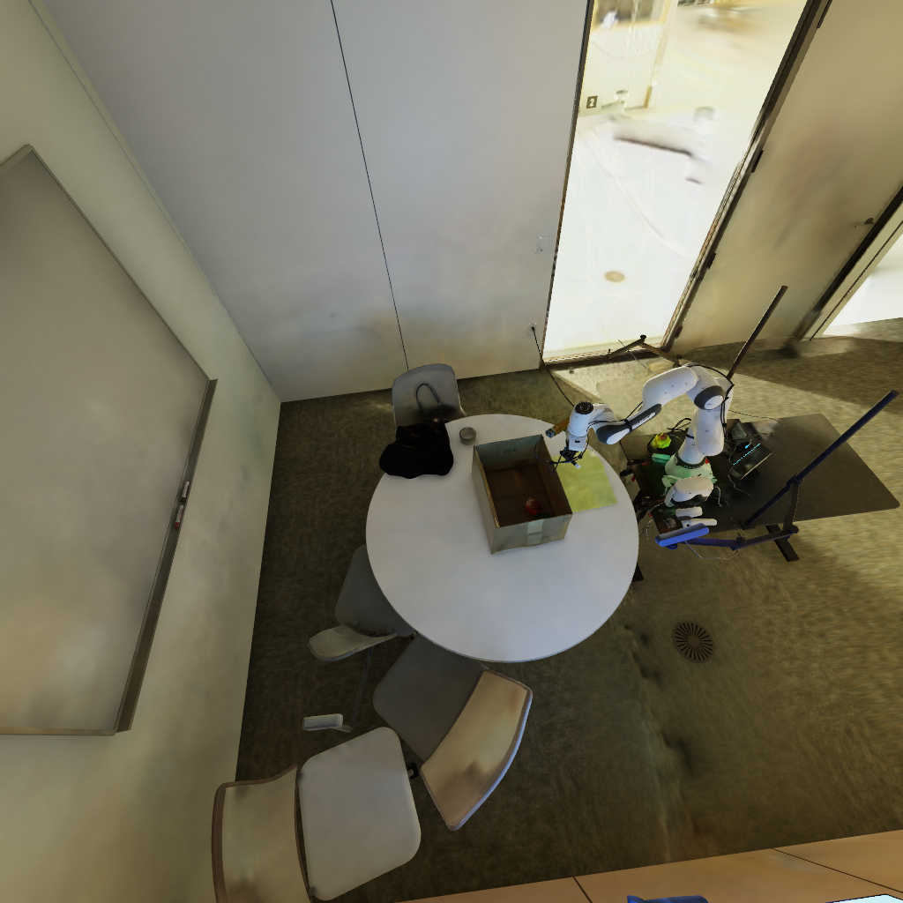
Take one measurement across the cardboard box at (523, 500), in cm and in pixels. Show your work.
True size ≈ 53.5 cm
Edges: (508, 440), (535, 545)
Apparent size = √((535 - 508)² + (545 - 440)²) = 108 px
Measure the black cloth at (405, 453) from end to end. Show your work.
True size ≈ 40.6 cm
Edges: (379, 460), (449, 444)
Apparent size = √((449 - 379)² + (460 - 444)²) = 72 px
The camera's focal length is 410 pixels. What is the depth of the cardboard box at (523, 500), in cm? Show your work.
Distance = focal length · true size / apparent size = 410 · 53.5 / 108 = 203.1 cm
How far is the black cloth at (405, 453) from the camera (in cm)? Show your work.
Distance = focal length · true size / apparent size = 410 · 40.6 / 72 = 231.2 cm
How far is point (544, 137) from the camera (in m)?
2.338
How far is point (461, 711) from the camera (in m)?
1.843
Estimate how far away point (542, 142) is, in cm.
235.7
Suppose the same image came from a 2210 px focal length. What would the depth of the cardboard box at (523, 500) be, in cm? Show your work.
Distance = focal length · true size / apparent size = 2210 · 53.5 / 108 = 1094.8 cm
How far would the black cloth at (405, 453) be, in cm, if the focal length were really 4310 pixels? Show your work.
Distance = focal length · true size / apparent size = 4310 · 40.6 / 72 = 2430.4 cm
